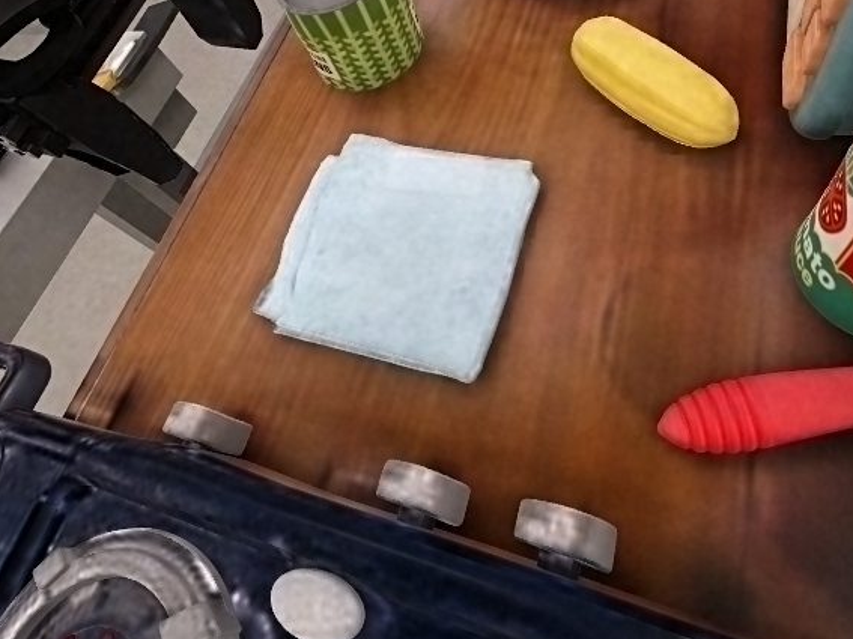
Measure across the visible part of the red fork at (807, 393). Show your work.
True size ≈ 2.0 cm
Opposite edges: (803, 370), (816, 435)
Apparent size = √((816 − 803)² + (435 − 370)²) = 66 px
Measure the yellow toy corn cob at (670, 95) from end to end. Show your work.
True size ≈ 8.7 cm
Opposite edges: (576, 32), (735, 138)
Apparent size = √((735 − 576)² + (138 − 32)²) = 191 px
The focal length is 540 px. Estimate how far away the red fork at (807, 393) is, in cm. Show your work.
Depth = focal length × true size / apparent size = 540 × 2.0 / 66 = 16.4 cm
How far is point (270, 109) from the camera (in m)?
0.310
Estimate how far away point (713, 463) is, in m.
0.180
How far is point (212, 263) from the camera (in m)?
0.267
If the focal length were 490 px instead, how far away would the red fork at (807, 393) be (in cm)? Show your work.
Depth = focal length × true size / apparent size = 490 × 2.0 / 66 = 14.8 cm
